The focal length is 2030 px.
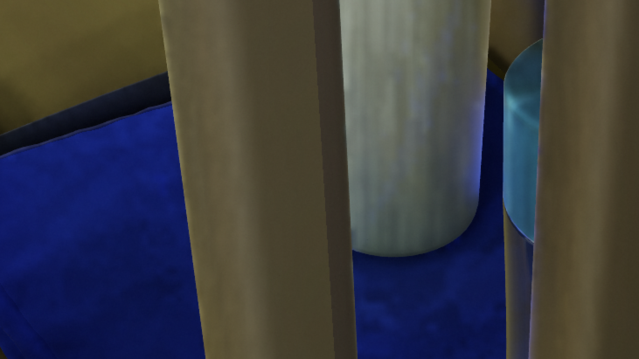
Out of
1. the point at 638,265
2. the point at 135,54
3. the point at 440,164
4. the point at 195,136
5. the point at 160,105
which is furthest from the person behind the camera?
the point at 135,54

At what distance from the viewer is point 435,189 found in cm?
51.2

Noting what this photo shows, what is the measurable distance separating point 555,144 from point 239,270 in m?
0.049

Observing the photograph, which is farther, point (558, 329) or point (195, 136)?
point (558, 329)

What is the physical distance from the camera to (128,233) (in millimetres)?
521

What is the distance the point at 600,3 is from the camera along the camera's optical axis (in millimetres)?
227

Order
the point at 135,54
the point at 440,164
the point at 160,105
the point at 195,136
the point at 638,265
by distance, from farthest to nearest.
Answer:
the point at 135,54 > the point at 160,105 > the point at 440,164 > the point at 638,265 > the point at 195,136

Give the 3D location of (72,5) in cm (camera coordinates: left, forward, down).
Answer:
(7.6, 62.5, -5.3)

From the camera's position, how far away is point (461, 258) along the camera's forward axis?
0.524 metres

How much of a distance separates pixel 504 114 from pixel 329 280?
16.9cm

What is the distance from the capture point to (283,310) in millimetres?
227

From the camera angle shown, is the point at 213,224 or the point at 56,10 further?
the point at 56,10

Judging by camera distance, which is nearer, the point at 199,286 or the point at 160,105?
the point at 199,286

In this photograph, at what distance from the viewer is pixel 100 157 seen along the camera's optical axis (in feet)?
1.776

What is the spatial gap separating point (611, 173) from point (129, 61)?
0.372m

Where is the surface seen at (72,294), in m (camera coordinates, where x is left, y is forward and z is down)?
(0.061, 0.506, 0.029)

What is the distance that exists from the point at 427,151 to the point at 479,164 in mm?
28

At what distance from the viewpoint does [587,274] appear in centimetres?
25.9

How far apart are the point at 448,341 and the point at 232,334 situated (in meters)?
0.268

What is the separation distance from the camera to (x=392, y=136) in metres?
0.498

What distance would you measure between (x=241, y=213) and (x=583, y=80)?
0.155 ft

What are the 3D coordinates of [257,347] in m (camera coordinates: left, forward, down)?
(0.007, 0.229, 0.019)

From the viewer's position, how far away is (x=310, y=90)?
8.16 inches
